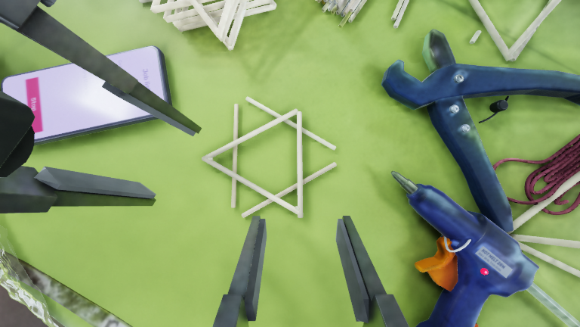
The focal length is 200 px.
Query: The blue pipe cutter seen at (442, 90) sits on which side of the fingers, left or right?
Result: Right
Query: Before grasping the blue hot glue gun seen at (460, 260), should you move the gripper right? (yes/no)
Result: Yes
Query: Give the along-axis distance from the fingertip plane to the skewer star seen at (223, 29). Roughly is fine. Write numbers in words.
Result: Twelve centimetres
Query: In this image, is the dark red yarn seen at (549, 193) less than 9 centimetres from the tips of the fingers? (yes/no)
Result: No
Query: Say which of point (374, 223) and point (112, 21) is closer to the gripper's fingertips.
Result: Point (374, 223)
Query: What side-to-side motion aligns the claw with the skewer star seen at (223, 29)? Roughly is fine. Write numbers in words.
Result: Six centimetres left
